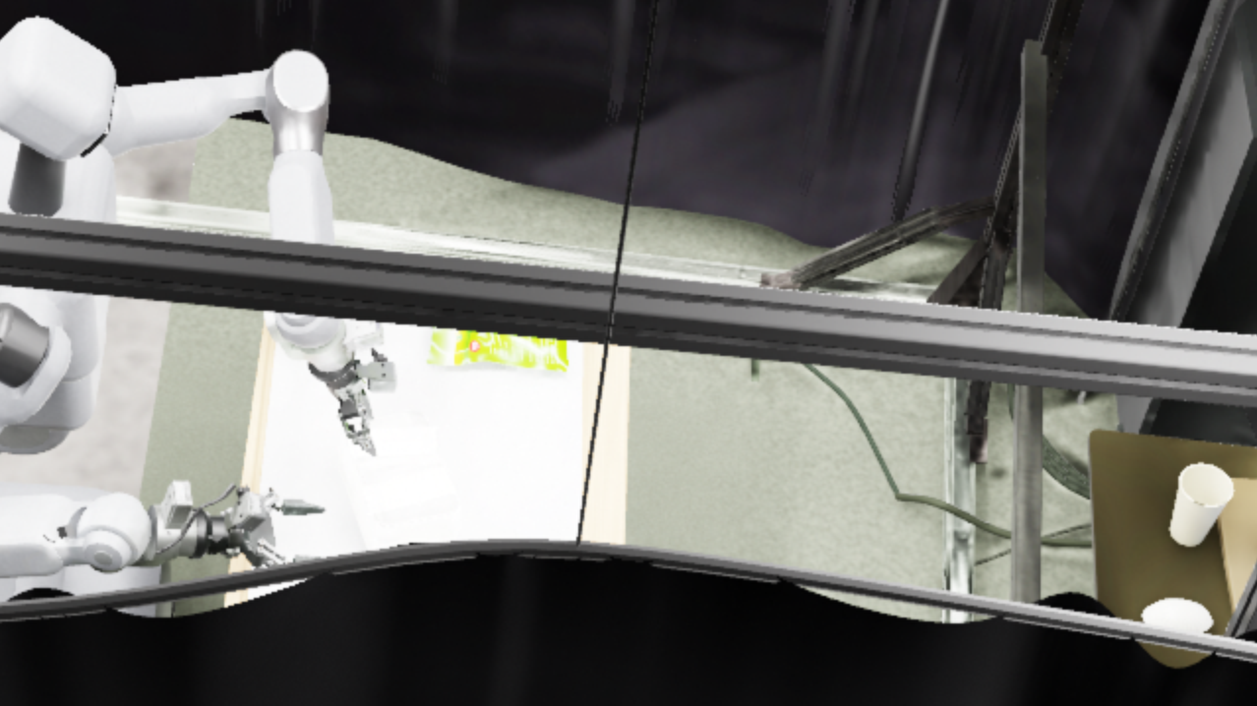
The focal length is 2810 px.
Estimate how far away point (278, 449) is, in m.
4.359
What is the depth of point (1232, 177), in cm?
471.2
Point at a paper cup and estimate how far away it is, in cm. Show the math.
Pixel: (1202, 504)
Edge pixels: (1193, 546), (1210, 466)
Apparent size = sqrt((1210 - 1193)^2 + (546 - 466)^2) = 82 px
True size ≈ 13.2 cm
Depth = focal length * true size / apparent size = 2810 * 13.2 / 82 = 452.3 cm
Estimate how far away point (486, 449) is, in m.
4.402
